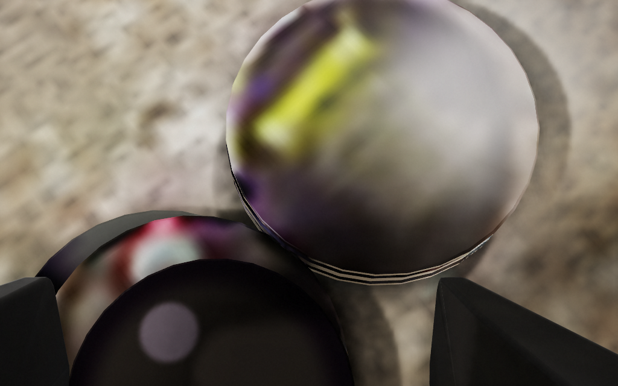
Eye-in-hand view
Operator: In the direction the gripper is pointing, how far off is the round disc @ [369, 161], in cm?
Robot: Roughly 1.8cm ahead of the tips.
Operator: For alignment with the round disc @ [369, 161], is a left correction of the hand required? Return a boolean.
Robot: False
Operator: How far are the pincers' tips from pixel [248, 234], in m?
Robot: 0.015m from the fingertips.
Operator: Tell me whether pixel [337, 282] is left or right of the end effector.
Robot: Confirmed: right.
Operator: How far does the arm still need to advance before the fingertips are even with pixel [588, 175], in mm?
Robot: Roughly 25mm.
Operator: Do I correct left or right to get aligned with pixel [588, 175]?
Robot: Looks like right.
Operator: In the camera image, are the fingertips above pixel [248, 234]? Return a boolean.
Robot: False.
